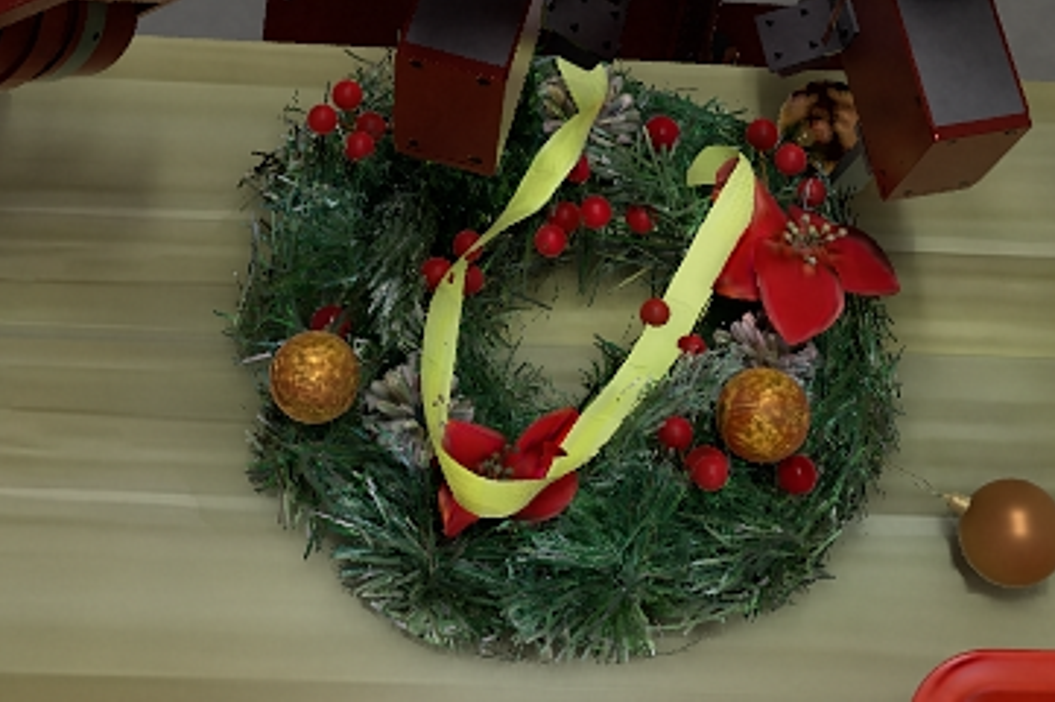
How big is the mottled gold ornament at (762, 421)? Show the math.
Physical size ~ 3.9 cm
Edges: (762, 366), (762, 461)
Apparent size = 461 - 366 = 95 px
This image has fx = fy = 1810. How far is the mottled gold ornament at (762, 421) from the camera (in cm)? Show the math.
Distance from the camera = focal length * physical size / apparent size = 1810 * 3.9 / 95 = 74.3 cm
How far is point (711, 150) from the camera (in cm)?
84.0
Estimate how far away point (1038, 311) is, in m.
0.891
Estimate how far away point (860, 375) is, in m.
0.816
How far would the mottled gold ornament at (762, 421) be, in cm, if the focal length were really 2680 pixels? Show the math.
Distance from the camera = focal length * physical size / apparent size = 2680 * 3.9 / 95 = 110.0 cm
